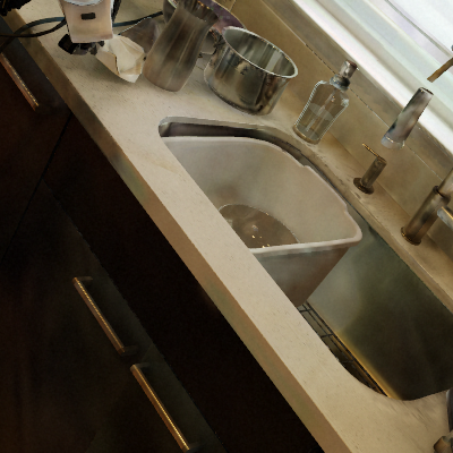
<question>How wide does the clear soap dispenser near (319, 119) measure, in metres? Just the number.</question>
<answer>0.07</answer>
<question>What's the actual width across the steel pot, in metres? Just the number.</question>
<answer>0.16</answer>
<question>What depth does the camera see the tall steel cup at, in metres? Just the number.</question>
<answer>1.57</answer>
